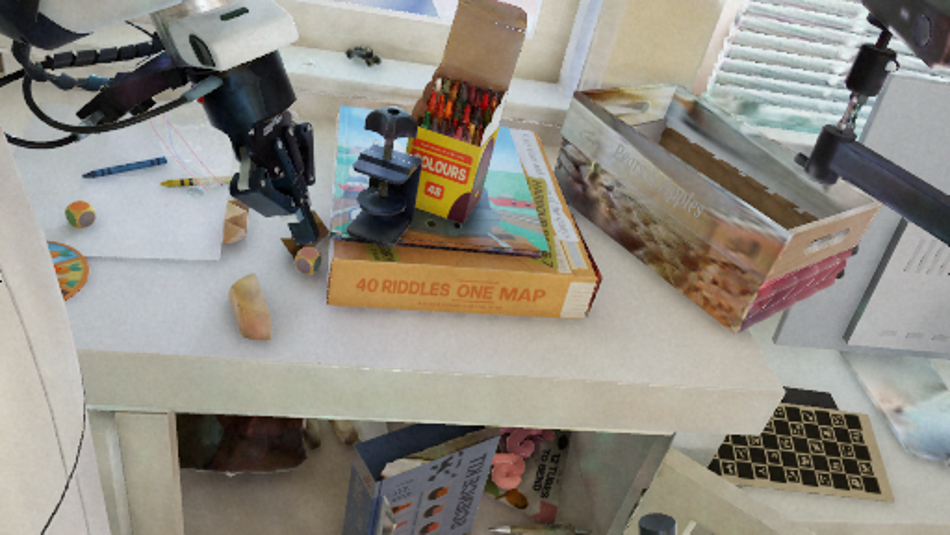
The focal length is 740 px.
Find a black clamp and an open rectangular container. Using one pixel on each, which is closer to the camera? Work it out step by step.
Black clamp: at (388, 201), depth ≈ 66.3 cm
Open rectangular container: at (655, 199), depth ≈ 78.9 cm
Depths: 66.3 < 78.9
Closer to the camera: black clamp
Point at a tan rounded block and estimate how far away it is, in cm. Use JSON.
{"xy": [251, 300], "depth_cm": 63.4}
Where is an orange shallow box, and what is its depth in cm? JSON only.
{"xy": [379, 274], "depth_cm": 66.8}
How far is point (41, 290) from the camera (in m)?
0.108
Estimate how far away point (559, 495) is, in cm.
103.8
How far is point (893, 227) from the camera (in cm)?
89.7
